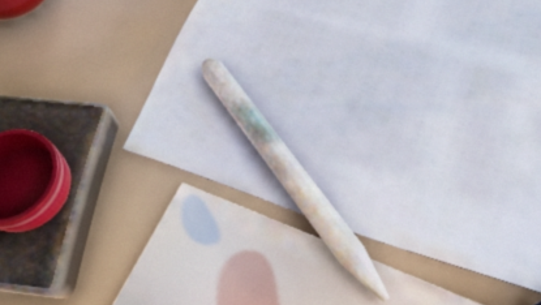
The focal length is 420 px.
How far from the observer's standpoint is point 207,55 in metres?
0.228

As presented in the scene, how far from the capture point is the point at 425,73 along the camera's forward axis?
0.228 m

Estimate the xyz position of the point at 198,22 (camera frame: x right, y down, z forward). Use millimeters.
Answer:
(-42, -74, 237)

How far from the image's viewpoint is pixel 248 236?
18.8 cm

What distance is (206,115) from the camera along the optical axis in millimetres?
213

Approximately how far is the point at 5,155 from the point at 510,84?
0.815ft

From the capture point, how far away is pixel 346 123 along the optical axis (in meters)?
0.215

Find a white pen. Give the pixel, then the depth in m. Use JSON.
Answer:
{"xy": [342, 240], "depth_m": 0.178}

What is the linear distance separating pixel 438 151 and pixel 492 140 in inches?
1.07

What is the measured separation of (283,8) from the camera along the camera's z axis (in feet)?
0.797

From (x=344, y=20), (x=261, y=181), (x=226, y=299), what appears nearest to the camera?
(x=226, y=299)

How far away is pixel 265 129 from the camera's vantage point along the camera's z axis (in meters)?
0.198

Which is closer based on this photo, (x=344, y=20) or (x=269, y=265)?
(x=269, y=265)

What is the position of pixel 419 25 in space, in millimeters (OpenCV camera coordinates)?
(82, -71, 241)

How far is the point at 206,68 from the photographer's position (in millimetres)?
213

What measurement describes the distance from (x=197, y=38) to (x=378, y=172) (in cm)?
12.1

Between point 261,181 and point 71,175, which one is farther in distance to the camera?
point 261,181

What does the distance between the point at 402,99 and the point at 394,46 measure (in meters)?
0.034
